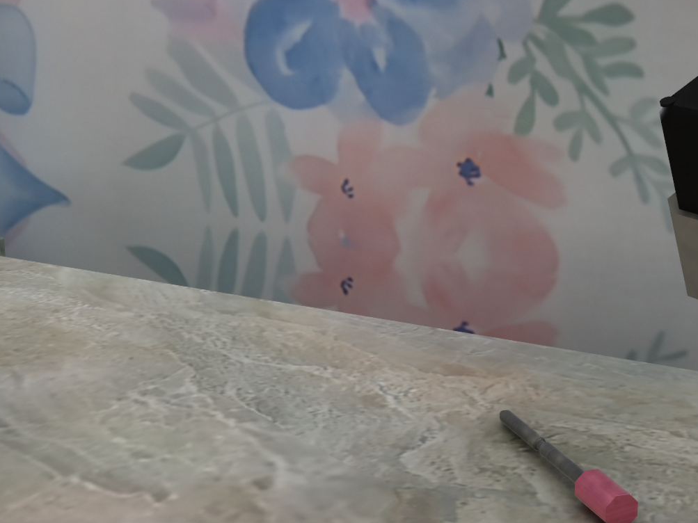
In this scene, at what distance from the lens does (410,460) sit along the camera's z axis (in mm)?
421

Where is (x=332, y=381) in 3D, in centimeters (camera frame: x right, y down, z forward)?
(-0.6, 4.7, 48.9)

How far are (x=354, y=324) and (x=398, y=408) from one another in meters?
0.096

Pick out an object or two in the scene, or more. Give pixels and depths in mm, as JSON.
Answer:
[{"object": "rod", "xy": [615, 514], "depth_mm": 372}]

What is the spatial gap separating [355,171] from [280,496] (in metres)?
0.272

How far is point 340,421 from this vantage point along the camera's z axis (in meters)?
0.452

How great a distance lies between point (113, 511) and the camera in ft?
1.261

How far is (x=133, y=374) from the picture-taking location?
49.4cm

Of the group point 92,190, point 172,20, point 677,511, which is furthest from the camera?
point 92,190

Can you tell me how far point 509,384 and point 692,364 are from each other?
13.8cm

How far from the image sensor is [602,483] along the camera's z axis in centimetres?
37.9

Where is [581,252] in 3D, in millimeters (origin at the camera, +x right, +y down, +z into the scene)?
(110, -4, 595)

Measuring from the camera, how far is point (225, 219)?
68.0 cm

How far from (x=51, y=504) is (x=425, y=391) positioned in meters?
0.153

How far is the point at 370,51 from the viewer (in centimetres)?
61.7

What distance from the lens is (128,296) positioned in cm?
58.9

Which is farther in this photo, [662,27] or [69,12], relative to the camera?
[69,12]

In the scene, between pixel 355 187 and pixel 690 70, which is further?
pixel 355 187
